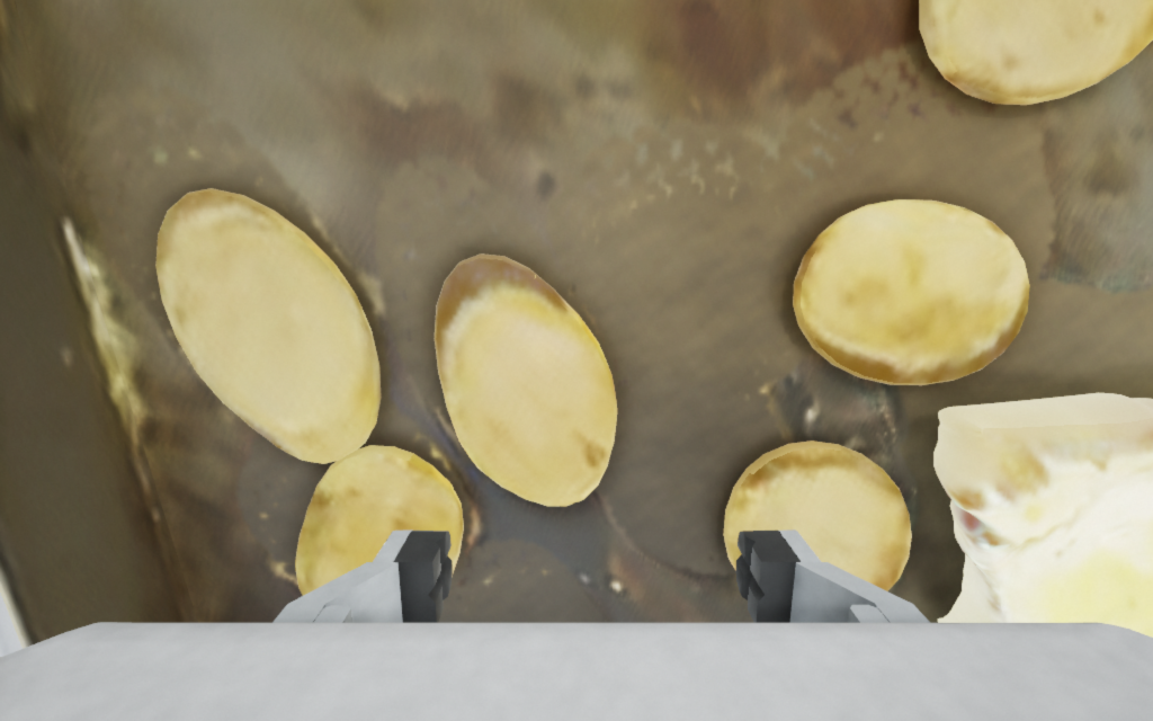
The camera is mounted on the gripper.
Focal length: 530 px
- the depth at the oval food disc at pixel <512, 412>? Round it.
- 21cm.
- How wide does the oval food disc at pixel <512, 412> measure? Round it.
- 7cm.
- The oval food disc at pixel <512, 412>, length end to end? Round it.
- 11cm.
